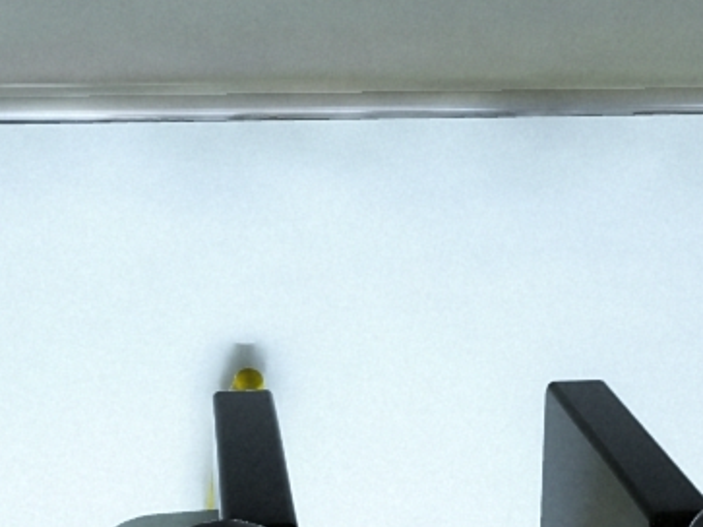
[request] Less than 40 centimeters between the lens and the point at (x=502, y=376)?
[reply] yes
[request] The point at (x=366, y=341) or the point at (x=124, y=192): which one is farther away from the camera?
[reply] the point at (x=366, y=341)
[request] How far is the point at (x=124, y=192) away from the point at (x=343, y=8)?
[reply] 3.7 centimeters
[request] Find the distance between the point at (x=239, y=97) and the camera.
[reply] 16.6 centimeters
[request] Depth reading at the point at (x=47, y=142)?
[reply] 16.7 centimeters
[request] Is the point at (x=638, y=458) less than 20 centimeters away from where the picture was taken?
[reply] yes
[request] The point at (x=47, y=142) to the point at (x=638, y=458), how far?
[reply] 7.7 centimeters
